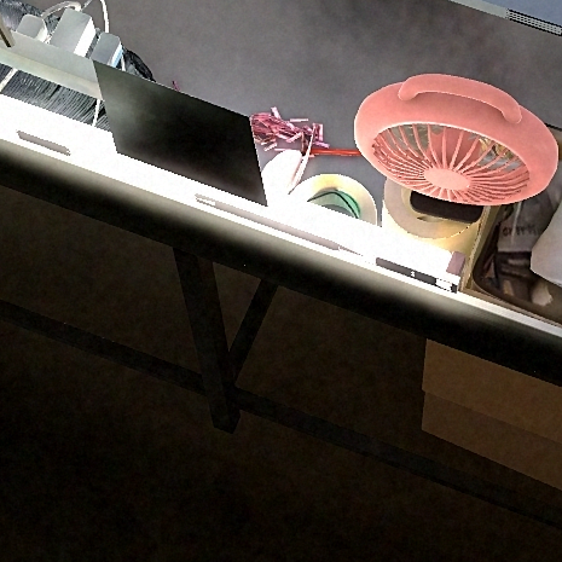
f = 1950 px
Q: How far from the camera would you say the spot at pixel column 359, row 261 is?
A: 2.5 meters
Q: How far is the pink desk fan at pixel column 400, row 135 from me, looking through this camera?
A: 2.4 meters
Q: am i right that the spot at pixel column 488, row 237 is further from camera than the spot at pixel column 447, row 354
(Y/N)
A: N
